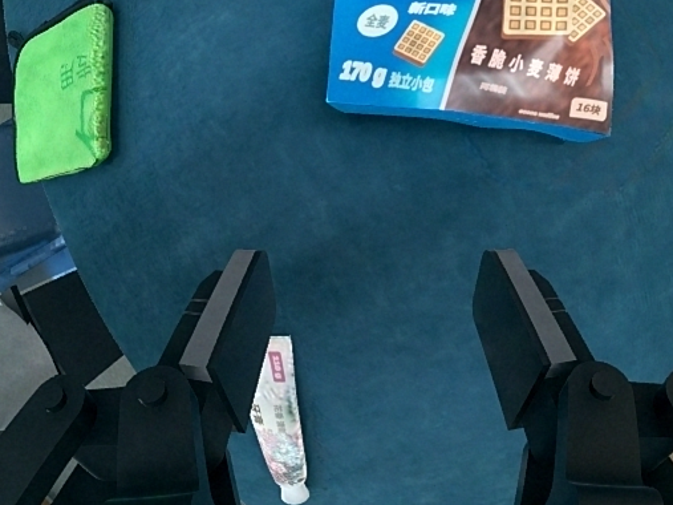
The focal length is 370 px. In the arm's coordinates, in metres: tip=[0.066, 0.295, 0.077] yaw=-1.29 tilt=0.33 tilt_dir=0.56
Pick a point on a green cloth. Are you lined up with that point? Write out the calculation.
Green cloth: pixel (43, 108)
Where the gripper would land: (391, 196)
Error right in the picture ~ -0.299 m
Error up in the picture ~ 0.082 m
Picture right, in the arm's axes = (cos(yaw), sin(yaw)) = (cos(-1.29), sin(-1.29)) = (0.277, -0.961)
Picture up, in the arm's axes = (-sin(yaw), cos(yaw)) = (0.961, 0.277)
Move = error right * picture right + error up * picture up = -0.299 * (0.277, -0.961) + 0.082 * (0.961, 0.277) = (-0.004, 0.310) m
Target = tip + move = (0.066, 0.295) + (-0.004, 0.310) = (0.062, 0.605) m
Length of the move = sqrt((-0.004)**2 + 0.310**2) = 0.310 m
Lined up (within 0.02 m)? 0.310 >= 0.02, so no
